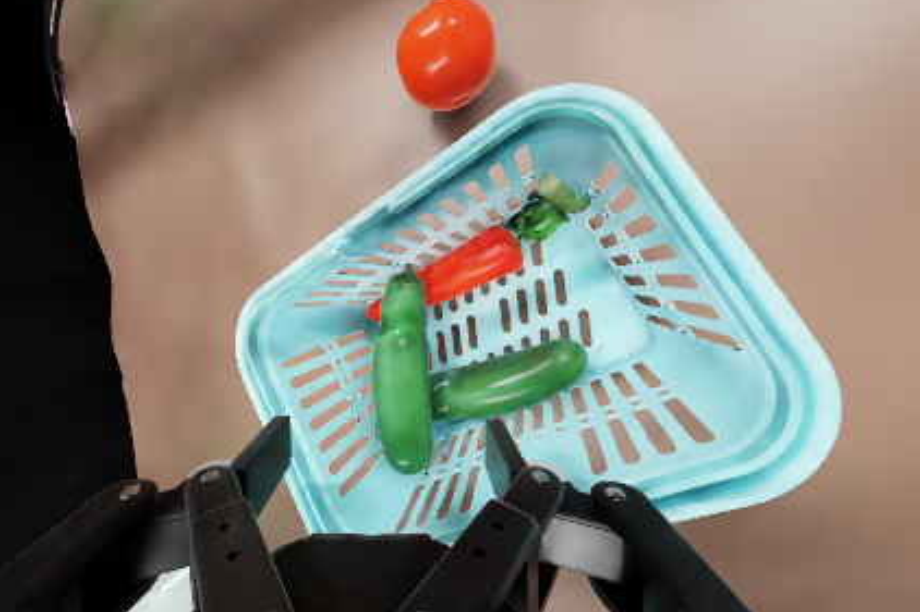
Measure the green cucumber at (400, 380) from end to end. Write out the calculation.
Physical size ≈ 16.1 cm
Edges: (394, 274), (406, 474)
Size in pixels = sqrt((406 - 394)^2 + (474 - 274)^2) = 200 px
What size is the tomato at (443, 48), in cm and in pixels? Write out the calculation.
Physical size ≈ 7.3 cm
Edges: (414, 16), (481, 90)
Size in pixels = sqrt((481 - 414)^2 + (90 - 16)^2) = 100 px
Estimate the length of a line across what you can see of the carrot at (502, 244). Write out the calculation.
Physical size ≈ 4.4 cm
Edges: (488, 227), (521, 267)
Size in pixels = sqrt((521 - 488)^2 + (267 - 227)^2) = 52 px
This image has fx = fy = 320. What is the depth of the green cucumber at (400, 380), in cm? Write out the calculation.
Distance = focal length * physical size / size in pixels = 320 * 16.1 / 200 = 25.8 cm
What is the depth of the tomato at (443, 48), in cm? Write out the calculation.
Distance = focal length * physical size / size in pixels = 320 * 7.3 / 100 = 23.4 cm
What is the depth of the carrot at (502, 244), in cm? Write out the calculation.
Distance = focal length * physical size / size in pixels = 320 * 4.4 / 52 = 27.1 cm
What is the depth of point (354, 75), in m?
0.36
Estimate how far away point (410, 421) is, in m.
0.26
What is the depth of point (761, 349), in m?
0.13
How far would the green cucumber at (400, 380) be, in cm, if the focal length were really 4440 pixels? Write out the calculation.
Distance = focal length * physical size / size in pixels = 4440 * 16.1 / 200 = 357.4 cm
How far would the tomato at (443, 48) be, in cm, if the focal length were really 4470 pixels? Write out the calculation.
Distance = focal length * physical size / size in pixels = 4470 * 7.3 / 100 = 326.3 cm
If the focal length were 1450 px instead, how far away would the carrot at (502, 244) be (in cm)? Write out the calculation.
Distance = focal length * physical size / size in pixels = 1450 * 4.4 / 52 = 122.7 cm
